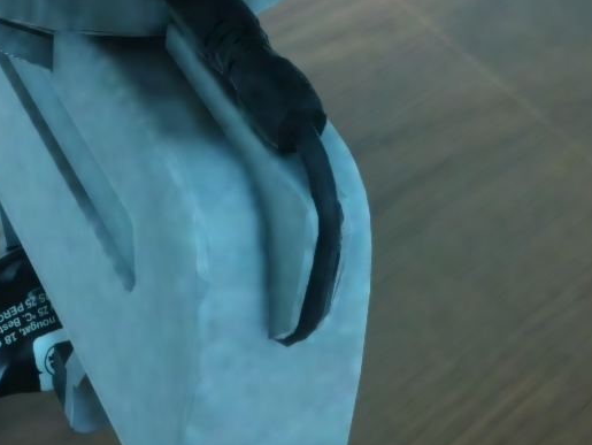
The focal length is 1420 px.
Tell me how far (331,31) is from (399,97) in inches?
2.09

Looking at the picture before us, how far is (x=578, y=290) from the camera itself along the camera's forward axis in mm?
512

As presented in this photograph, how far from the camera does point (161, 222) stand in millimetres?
235

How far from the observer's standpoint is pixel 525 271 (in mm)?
515

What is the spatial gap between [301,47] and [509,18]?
0.109m

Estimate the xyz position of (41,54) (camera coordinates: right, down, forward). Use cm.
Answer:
(-4.8, -3.2, 27.2)

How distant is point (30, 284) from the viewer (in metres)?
0.349

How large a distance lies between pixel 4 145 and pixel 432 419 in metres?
0.192

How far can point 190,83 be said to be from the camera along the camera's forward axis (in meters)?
0.250

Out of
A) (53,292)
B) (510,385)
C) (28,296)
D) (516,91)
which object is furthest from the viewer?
(516,91)

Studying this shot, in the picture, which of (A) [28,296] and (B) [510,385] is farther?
(B) [510,385]

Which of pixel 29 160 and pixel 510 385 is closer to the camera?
pixel 29 160

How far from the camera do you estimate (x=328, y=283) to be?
0.742 ft

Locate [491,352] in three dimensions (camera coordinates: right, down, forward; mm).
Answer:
(66, 44, 480)

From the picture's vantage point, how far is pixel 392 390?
0.459m

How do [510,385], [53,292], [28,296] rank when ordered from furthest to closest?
[510,385] → [28,296] → [53,292]

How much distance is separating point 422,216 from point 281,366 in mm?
293

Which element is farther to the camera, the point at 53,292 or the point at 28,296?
the point at 28,296

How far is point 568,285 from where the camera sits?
513 mm

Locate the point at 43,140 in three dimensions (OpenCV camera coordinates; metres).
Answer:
(-0.051, -0.016, 0.288)

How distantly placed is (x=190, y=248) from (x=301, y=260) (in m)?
0.019

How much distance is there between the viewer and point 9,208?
0.317 metres

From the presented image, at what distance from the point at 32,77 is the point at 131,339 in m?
0.067
